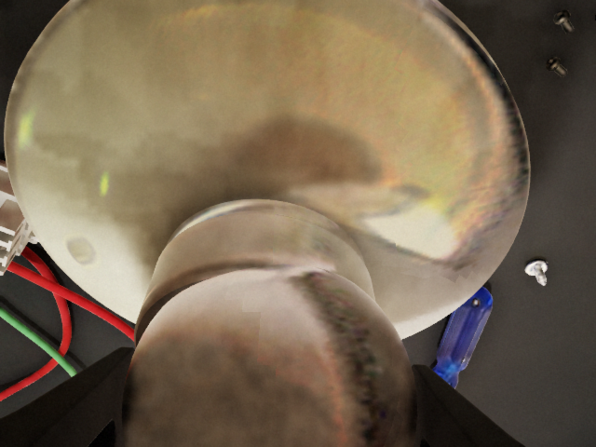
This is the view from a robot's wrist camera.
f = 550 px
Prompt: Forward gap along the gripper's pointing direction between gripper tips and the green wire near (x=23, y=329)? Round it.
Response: Still 14 centimeters.

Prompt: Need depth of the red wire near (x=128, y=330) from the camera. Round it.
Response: Its depth is about 27 centimeters.

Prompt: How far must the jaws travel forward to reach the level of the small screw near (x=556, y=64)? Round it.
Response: Still 10 centimeters.

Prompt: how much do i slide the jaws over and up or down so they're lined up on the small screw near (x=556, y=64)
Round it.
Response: Shift it 9 centimeters right and 5 centimeters up.

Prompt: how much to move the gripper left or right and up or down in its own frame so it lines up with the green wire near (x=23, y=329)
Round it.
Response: The in-plane displacement from the gripper axis to the green wire near (x=23, y=329) amounts to 14 centimeters left and 9 centimeters down.

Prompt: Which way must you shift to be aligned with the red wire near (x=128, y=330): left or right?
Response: left

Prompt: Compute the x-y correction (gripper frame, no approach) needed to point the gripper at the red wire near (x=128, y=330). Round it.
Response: Aligning the claw with the red wire near (x=128, y=330) in the gripper frame takes 8 centimeters left and 9 centimeters down.

